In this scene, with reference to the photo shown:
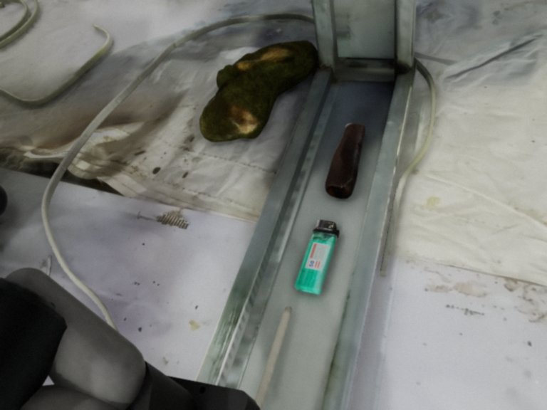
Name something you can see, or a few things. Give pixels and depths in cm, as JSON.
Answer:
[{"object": "dark brown block", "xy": [340, 165], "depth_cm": 50.6}, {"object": "thin off-white rod", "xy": [280, 329], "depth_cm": 38.7}, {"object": "green lighter", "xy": [318, 259], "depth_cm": 45.0}]

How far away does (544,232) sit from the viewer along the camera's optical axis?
44.3cm

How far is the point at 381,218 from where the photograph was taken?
18.04 inches

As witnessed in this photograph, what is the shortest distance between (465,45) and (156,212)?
0.471 m

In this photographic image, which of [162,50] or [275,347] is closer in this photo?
[275,347]

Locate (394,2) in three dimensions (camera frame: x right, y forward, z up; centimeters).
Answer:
(14.4, 55.7, 24.1)

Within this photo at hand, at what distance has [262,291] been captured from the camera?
0.452 meters

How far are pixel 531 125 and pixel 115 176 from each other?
0.498m

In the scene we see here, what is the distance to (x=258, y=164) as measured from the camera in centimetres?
56.6

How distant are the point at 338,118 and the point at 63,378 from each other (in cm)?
45.7

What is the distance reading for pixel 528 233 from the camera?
1.460ft

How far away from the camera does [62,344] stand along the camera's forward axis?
0.706ft

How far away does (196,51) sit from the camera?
29.61 inches

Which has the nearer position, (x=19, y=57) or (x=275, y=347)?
(x=275, y=347)

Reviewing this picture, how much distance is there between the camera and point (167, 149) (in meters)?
0.613

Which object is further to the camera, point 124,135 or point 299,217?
point 124,135

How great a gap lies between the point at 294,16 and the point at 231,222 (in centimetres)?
41.1

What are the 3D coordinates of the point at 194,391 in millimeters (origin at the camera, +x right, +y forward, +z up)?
(-46, 269, -107)
